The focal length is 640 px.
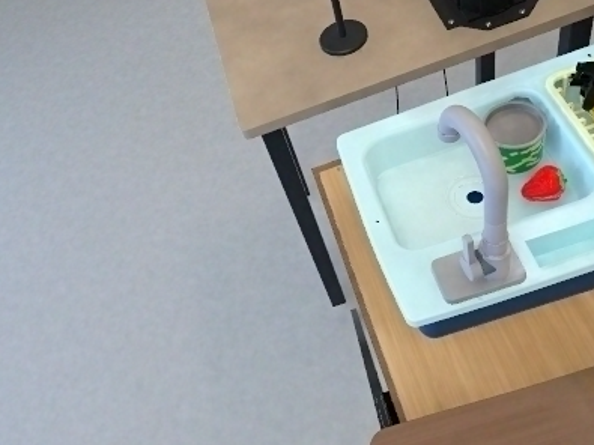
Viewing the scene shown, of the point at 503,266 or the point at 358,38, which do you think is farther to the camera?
the point at 358,38

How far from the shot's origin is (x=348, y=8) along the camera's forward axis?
105.7 centimetres

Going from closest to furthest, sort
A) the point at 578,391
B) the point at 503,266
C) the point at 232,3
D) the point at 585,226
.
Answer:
1. the point at 578,391
2. the point at 503,266
3. the point at 585,226
4. the point at 232,3

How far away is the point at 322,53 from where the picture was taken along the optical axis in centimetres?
101.2

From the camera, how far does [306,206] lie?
49.09 inches

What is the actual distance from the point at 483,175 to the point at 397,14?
587 mm

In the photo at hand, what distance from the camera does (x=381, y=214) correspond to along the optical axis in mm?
704

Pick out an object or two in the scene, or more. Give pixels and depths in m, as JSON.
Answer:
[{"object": "green can", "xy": [513, 157], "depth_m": 0.733}, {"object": "gray faucet", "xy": [487, 256], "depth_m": 0.595}, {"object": "red toy", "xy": [552, 190], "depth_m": 0.699}]

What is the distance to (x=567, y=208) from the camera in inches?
25.91

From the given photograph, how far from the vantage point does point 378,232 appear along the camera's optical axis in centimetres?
69.2

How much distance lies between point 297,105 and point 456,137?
430mm

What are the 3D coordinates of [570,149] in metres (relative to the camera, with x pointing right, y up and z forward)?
(0.291, 0.078, 0.709)

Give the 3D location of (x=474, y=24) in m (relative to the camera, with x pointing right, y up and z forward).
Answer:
(0.260, 0.292, 0.964)

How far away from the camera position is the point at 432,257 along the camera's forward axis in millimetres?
661

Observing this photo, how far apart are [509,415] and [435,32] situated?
2.028 feet

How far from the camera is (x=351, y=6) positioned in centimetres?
105.7

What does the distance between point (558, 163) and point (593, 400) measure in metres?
0.299

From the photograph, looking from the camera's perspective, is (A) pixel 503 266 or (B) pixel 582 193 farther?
(B) pixel 582 193
